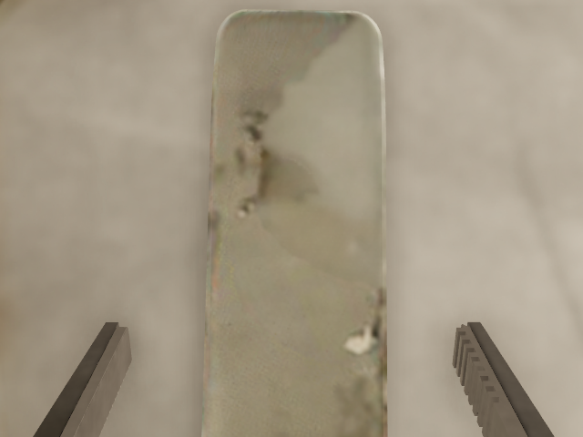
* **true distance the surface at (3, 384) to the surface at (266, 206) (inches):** 4
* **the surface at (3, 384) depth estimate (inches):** 7
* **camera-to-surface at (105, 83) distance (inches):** 8
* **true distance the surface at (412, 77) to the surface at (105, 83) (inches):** 4
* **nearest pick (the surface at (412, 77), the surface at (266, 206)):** surface at (266, 206)
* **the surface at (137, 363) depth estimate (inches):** 7
